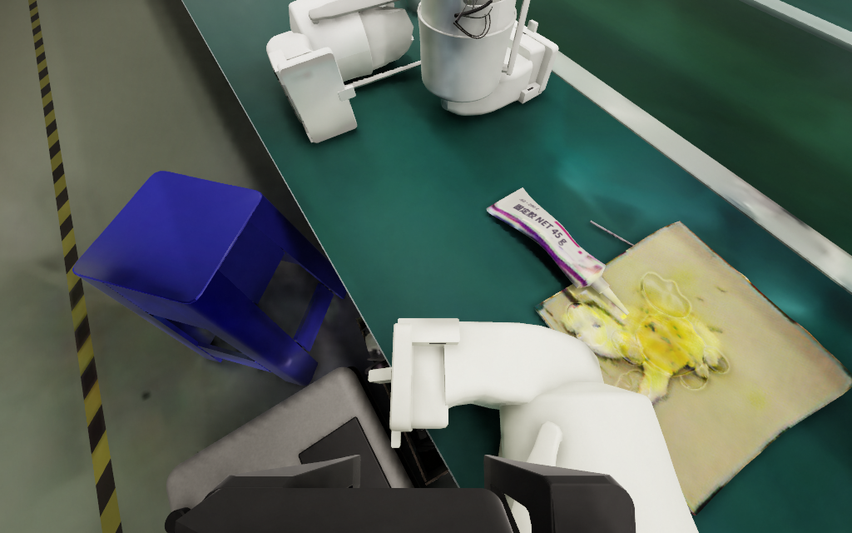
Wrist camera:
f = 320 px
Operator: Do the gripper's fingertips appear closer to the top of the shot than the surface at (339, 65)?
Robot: No
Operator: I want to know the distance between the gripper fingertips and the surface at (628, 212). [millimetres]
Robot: 338
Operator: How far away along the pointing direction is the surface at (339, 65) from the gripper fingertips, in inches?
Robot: 8.6
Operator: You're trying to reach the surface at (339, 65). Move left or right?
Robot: left
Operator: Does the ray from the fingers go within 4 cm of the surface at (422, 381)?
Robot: Yes
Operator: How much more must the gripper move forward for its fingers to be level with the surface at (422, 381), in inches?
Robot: 1.5
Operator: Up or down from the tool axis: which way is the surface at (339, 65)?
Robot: up
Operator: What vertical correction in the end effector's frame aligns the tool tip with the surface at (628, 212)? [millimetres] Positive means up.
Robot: 171
